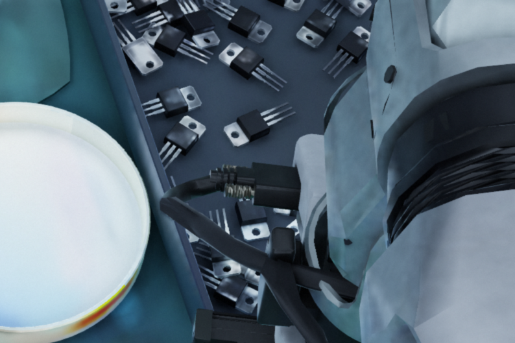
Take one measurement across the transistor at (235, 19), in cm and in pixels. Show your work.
Physical size ≈ 1.1 cm
Opposite edges: (230, 29), (243, 6)
Size in the image = √((243 − 230)² + (29 − 6)²) = 26 px
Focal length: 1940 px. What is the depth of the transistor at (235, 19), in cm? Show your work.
Depth = focal length × physical size ÷ size in the image = 1940 × 1.1 ÷ 26 = 82.1 cm
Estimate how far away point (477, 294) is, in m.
0.38
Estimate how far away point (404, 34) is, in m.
0.45
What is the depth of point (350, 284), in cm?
52.0
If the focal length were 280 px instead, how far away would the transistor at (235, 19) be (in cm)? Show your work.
Depth = focal length × physical size ÷ size in the image = 280 × 1.1 ÷ 26 = 11.8 cm
